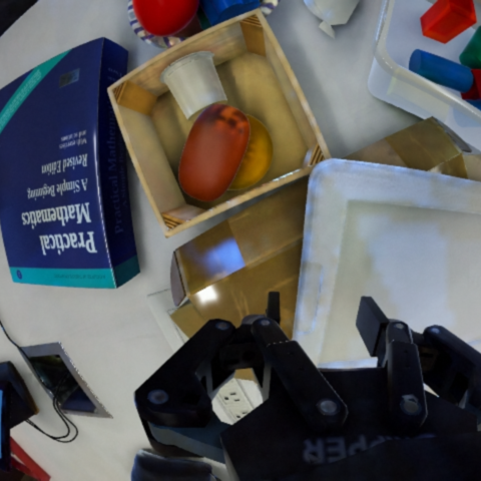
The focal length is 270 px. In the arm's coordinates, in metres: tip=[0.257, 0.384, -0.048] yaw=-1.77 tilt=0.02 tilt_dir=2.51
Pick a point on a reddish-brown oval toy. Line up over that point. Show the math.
Reddish-brown oval toy: pixel (229, 130)
Going straight down, the gripper lands at: (313, 286)
Error right in the image ≈ -0.071 m
Error up in the image ≈ 0.107 m
Image right, in the arm's axes = (cos(yaw), sin(yaw)) = (cos(-1.77), sin(-1.77)) = (-0.198, -0.980)
Image up, in the arm's axes = (-sin(yaw), cos(yaw)) = (0.980, -0.198)
Move = error right * image right + error up * image up = -0.071 * (-0.198, -0.980) + 0.107 * (0.980, -0.198) = (0.119, 0.048) m
Goal = tip + move = (0.257, 0.384) + (0.119, 0.048) = (0.376, 0.432) m
Distance to move = sqrt(0.119^2 + 0.048^2) = 0.128 m
Lined up to begin with (within 0.02 m)? 0.128 >= 0.02, so no
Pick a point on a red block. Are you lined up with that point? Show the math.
Red block: pixel (457, 15)
Going straight down, the gripper lands at: (313, 286)
Error right in the image ≈ 0.111 m
Error up in the image ≈ 0.246 m
Image right, in the arm's axes = (cos(yaw), sin(yaw)) = (cos(-1.77), sin(-1.77)) = (-0.198, -0.980)
Image up, in the arm's axes = (-sin(yaw), cos(yaw)) = (0.980, -0.198)
Move = error right * image right + error up * image up = 0.111 * (-0.198, -0.980) + 0.246 * (0.980, -0.198) = (0.219, -0.157) m
Goal = tip + move = (0.257, 0.384) + (0.219, -0.157) = (0.476, 0.227) m
Distance to move = sqrt(0.219^2 + (-0.157)^2) = 0.269 m
Lined up (within 0.02 m)? 0.269 >= 0.02, so no
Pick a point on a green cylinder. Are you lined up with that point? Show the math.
Green cylinder: pixel (469, 57)
Going straight down, the gripper lands at: (313, 286)
Error right in the image ≈ 0.149 m
Error up in the image ≈ 0.228 m
Image right, in the arm's axes = (cos(yaw), sin(yaw)) = (cos(-1.77), sin(-1.77)) = (-0.198, -0.980)
Image up, in the arm's axes = (-sin(yaw), cos(yaw)) = (0.980, -0.198)
Move = error right * image right + error up * image up = 0.149 * (-0.198, -0.980) + 0.228 * (0.980, -0.198) = (0.194, -0.191) m
Goal = tip + move = (0.257, 0.384) + (0.194, -0.191) = (0.451, 0.193) m
Distance to move = sqrt(0.194^2 + (-0.191)^2) = 0.272 m
Lined up (within 0.02 m)? 0.272 >= 0.02, so no
